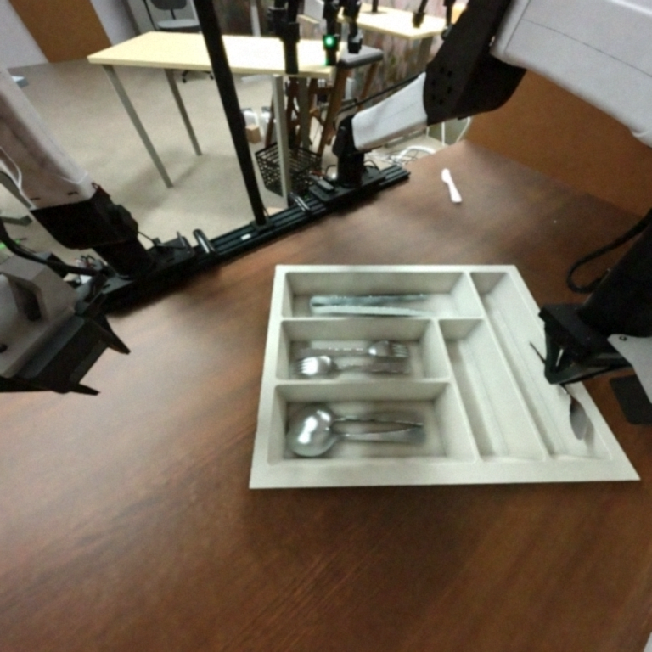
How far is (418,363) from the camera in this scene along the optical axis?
398mm

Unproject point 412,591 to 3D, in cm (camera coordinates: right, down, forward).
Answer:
(9.2, 28.2, 26.1)

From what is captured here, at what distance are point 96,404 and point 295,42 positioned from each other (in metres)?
1.628

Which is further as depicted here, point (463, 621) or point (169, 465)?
point (169, 465)

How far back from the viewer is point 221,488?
0.308 metres

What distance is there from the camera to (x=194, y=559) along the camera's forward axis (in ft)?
0.894

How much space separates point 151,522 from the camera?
28.9 centimetres

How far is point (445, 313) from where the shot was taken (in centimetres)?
45.1

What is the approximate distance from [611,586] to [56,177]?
76.9 centimetres

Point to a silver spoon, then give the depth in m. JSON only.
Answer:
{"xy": [306, 448], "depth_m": 0.318}

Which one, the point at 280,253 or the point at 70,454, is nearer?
the point at 70,454

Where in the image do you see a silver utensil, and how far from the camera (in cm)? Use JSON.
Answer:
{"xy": [386, 346], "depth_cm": 39.3}

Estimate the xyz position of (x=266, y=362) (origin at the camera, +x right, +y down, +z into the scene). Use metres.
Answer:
(-0.084, 0.050, 0.344)

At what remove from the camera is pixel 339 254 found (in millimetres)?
533

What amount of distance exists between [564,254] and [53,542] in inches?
37.80

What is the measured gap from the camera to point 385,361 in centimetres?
40.0

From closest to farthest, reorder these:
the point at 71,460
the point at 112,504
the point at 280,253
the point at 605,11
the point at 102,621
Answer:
the point at 605,11 < the point at 102,621 < the point at 112,504 < the point at 71,460 < the point at 280,253

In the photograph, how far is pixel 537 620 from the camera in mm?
251

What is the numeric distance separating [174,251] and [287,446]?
1.334ft
